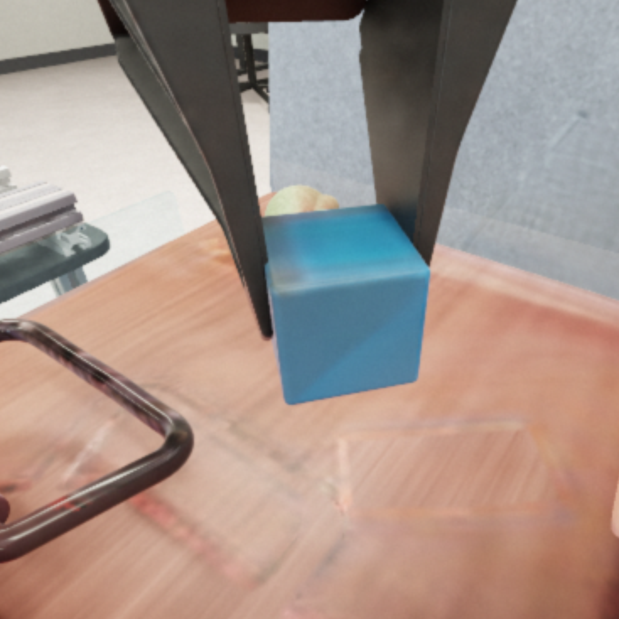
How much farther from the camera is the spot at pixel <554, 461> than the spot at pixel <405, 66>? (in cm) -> roughly 6.5cm
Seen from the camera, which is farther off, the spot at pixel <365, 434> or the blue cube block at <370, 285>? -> the spot at pixel <365, 434>
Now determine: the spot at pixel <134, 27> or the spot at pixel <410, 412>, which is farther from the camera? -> the spot at pixel <410, 412>
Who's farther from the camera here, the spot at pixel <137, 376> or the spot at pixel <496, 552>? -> the spot at pixel <137, 376>
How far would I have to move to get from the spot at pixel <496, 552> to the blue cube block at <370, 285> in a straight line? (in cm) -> roughly 10.0cm
